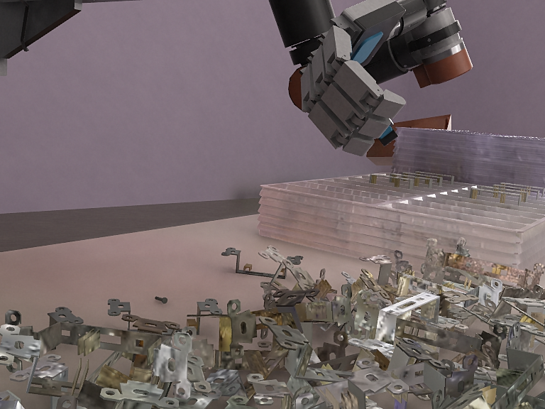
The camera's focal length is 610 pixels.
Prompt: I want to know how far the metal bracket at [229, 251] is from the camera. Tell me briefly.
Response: Depth: 60.9 cm.

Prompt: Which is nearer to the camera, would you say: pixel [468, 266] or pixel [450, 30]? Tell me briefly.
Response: Looks like pixel [468, 266].

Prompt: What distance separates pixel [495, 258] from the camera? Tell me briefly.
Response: Looks like 62.0 cm.

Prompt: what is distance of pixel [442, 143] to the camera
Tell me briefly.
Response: Estimated at 109.9 cm.

